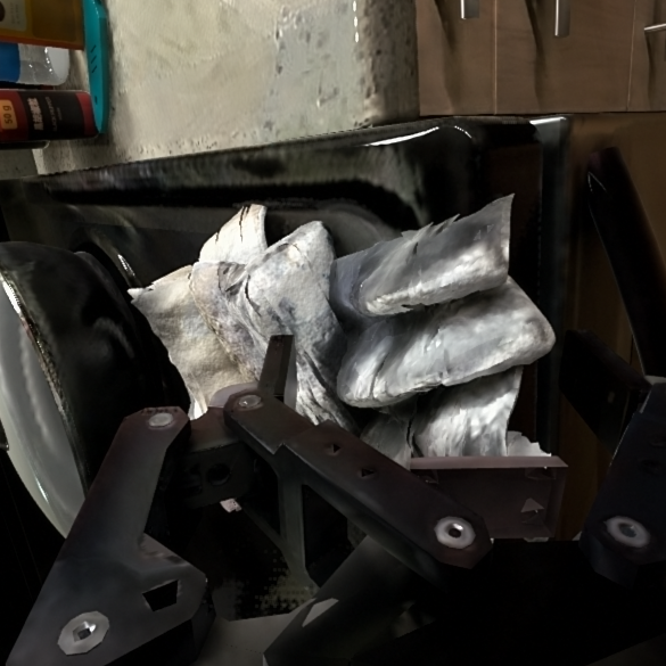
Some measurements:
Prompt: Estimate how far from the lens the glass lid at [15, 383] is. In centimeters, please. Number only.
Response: 34.2

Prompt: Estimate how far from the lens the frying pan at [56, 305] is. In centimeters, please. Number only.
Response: 33.5

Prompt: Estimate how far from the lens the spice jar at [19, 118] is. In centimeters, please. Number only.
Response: 41.5

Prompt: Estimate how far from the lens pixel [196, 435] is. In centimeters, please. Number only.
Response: 11.3

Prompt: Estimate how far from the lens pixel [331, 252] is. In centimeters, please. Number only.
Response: 20.6

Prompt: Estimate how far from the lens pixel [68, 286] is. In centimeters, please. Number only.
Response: 35.0

